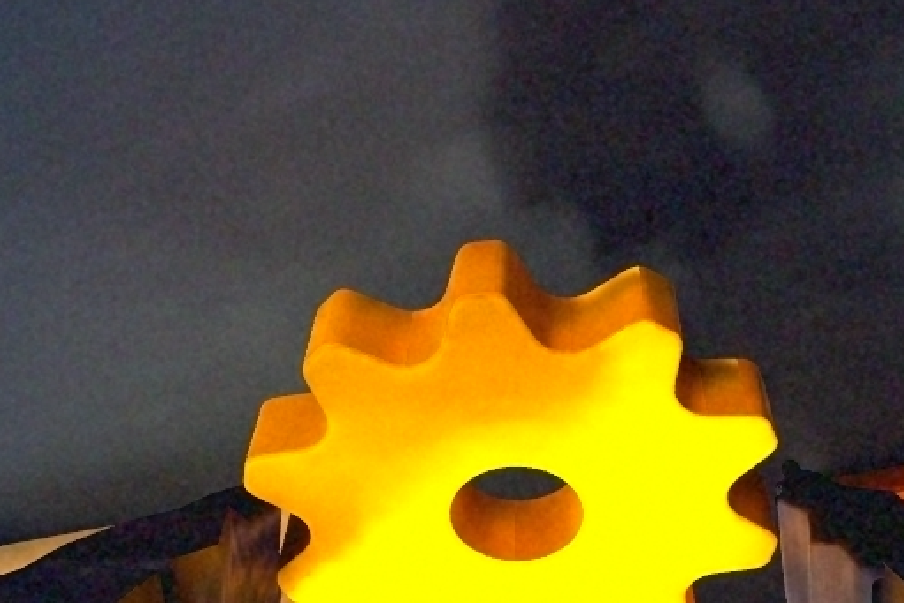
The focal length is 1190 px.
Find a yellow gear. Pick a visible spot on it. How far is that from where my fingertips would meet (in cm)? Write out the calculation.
Where the fingertips would meet: at (529, 494), depth: about 12.9 cm
Yellow gear: at (607, 430), depth: about 11.2 cm
Ahead = object depth - fingertip depth = 11.2 - 12.9 = -1.7 cm
Right of the fingertips: about 0.8 cm
Down from the fingertips: about -0.9 cm
Distance = sqrt(ahead^2 + right^2 + down^2) = sqrt((-1.7)^2 + 0.8^2 + (-0.9)^2) = 2.1 cm
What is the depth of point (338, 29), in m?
0.14
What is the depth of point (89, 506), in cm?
18.8
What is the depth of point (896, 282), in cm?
16.7
